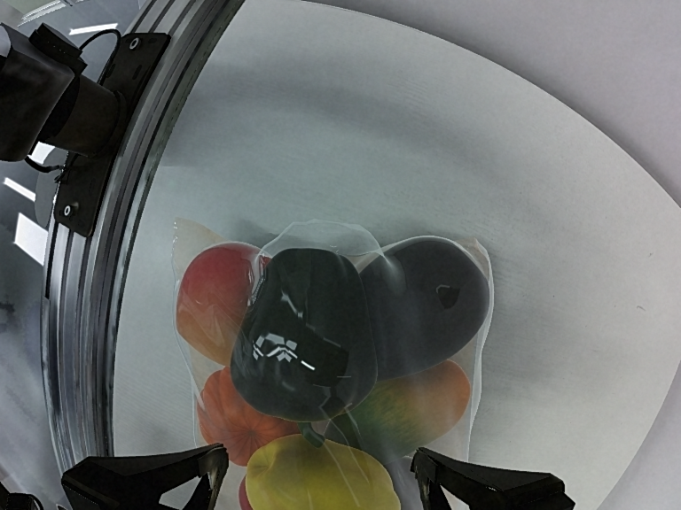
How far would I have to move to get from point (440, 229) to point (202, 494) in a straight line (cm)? 22.0 cm
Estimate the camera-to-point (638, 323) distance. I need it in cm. 21.7 cm
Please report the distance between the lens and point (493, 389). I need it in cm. 22.1 cm
